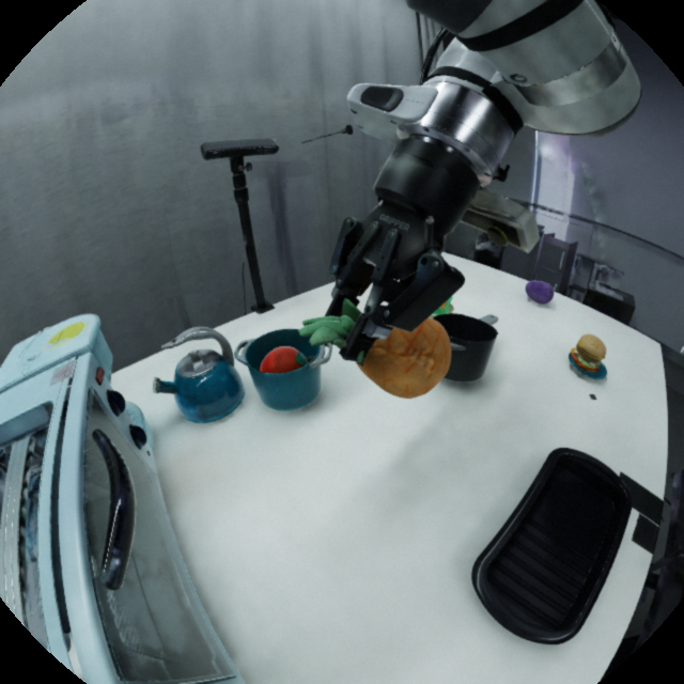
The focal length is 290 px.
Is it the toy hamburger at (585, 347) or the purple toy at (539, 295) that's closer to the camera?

The toy hamburger.

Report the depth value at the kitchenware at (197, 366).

399mm.

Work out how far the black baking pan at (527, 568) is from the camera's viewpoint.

205mm.

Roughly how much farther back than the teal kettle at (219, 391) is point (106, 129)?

126mm.

